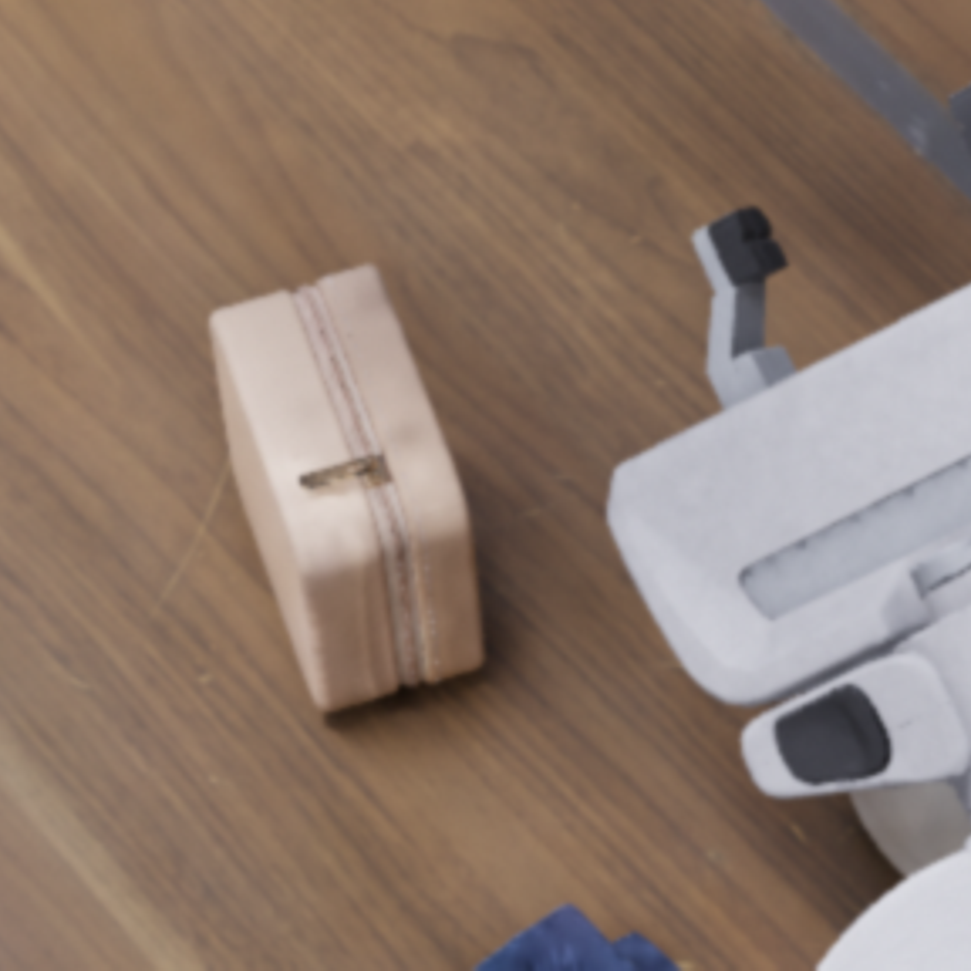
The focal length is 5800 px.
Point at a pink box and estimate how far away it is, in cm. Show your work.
Position in the image: (359, 527)
Opposite edges: (283, 290), (415, 683)
Apparent size = sqrt((415 - 283)^2 + (683 - 290)^2) = 415 px
Actual size ≈ 12.1 cm
Distance = focal length * actual size / apparent size = 5800 * 12.1 / 415 = 169.1 cm
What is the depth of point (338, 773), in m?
1.668
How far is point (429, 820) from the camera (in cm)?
165.9
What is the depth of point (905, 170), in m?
1.790
